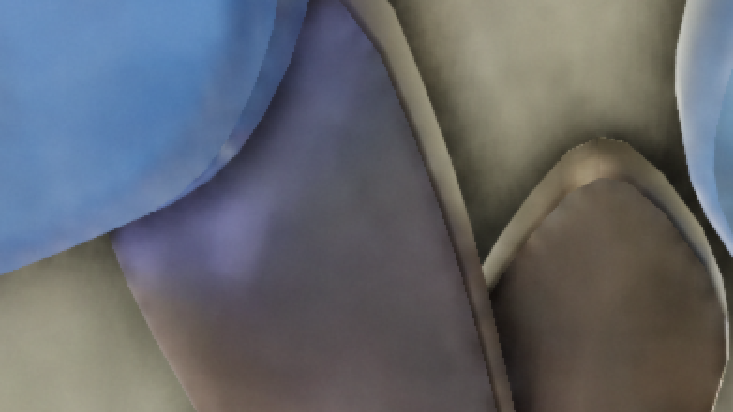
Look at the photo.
(1) pixel (105, 338) vs pixel (400, 58), which is further away
Tell me briefly.
Solution: Pixel (105, 338) is deeper.
(2) If I drew a straight line from pixel (732, 345) to pixel (400, 58), how long would it be? Tell me briefly.
Solution: About 0.032 m apart.
(3) Please give distance of pixel (379, 111) from pixel (300, 190). Tell me briefly.
Solution: About 0.006 m apart.
(4) How far does the camera sit from pixel (379, 111)? Tell me briefly.
Solution: Estimated at 0.072 m.
(5) Pixel (171, 68) — depth? Tell me briefly.
Solution: Depth: 0.068 m.
(6) Distance of pixel (289, 375) from the lens? Tell me briefly.
Solution: Estimated at 0.081 m.
(7) What's the camera depth reading for pixel (300, 190)? Tell me briefly.
Solution: Estimated at 0.075 m.
(8) Range to pixel (732, 345)? Tell me briefly.
Solution: Around 0.090 m.
